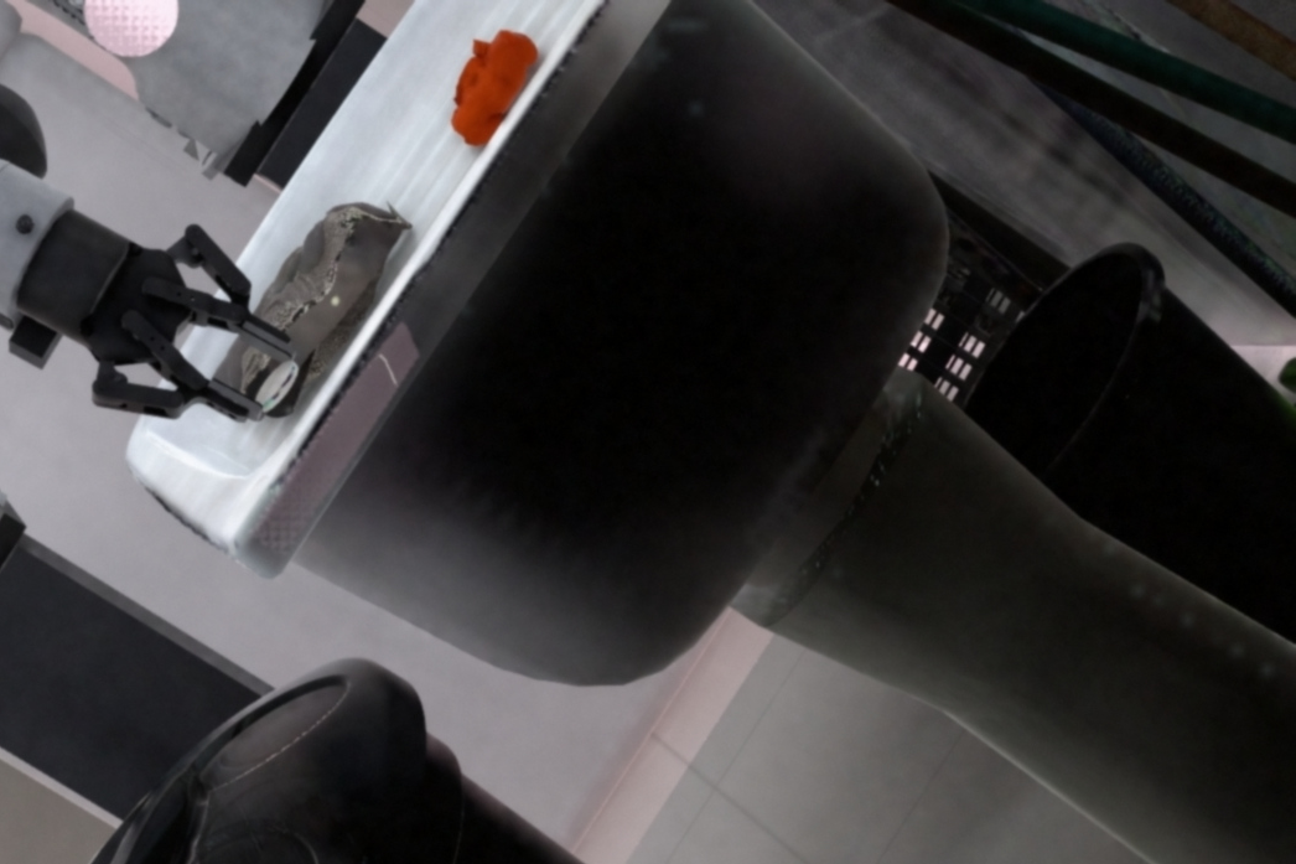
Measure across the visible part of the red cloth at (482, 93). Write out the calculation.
Actual span: about 8.1 cm
Endpoints: (461, 136), (513, 32)
Span in pixels = sqrt((513 - 461)^2 + (136 - 32)^2) = 116 px
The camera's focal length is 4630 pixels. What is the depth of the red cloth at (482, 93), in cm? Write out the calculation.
Distance = focal length * actual span / span in pixels = 4630 * 8.1 / 116 = 323.3 cm
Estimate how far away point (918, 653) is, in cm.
308.4
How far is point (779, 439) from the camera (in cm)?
300.8
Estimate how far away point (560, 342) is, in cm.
295.6
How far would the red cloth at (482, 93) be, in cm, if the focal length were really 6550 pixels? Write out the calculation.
Distance = focal length * actual span / span in pixels = 6550 * 8.1 / 116 = 457.4 cm
